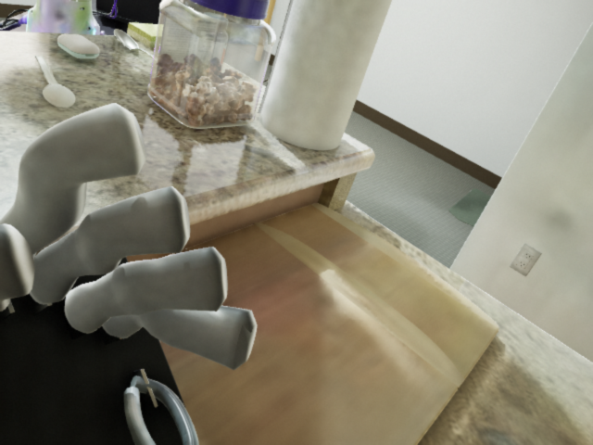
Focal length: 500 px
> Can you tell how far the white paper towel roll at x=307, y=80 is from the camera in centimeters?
66.9
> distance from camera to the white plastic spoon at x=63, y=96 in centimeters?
60.5
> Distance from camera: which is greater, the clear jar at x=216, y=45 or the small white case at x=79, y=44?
small white case
